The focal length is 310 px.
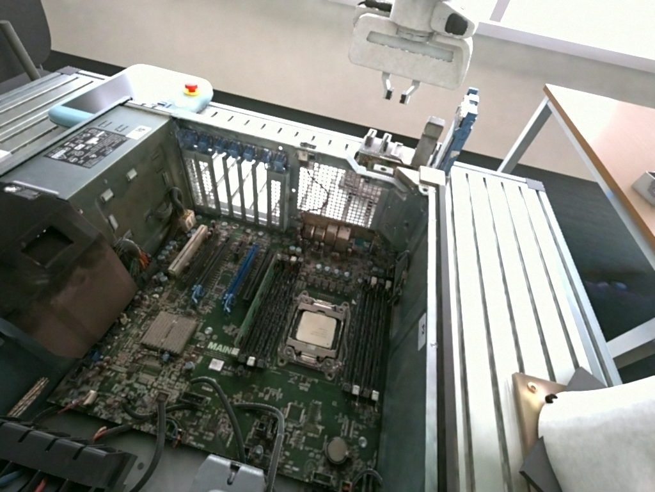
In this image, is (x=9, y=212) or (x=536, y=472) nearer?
(x=9, y=212)

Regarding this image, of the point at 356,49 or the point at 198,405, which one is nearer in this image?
the point at 198,405

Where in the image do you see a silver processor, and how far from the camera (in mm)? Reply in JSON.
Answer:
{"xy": [317, 331], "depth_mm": 369}

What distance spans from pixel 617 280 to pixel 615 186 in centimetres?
118.5

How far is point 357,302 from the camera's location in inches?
16.26

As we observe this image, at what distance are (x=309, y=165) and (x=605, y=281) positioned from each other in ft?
6.825

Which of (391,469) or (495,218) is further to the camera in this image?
(495,218)

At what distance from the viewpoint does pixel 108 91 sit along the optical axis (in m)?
0.648

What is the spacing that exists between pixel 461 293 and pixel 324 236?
229mm

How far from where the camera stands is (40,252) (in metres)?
0.252

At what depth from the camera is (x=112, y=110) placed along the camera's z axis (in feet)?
1.227

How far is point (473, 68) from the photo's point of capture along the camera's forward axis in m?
2.077

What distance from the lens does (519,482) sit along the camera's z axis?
324 millimetres

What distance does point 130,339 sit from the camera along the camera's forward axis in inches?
13.47

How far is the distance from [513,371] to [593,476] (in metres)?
0.132

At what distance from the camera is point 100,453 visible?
0.216 m

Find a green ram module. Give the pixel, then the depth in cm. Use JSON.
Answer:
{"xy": [269, 275], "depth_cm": 39.7}

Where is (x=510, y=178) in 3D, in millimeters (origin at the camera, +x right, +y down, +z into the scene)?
(424, -157, 717)

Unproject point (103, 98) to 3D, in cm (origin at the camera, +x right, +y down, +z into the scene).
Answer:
(-45.4, -29.8, 62.7)
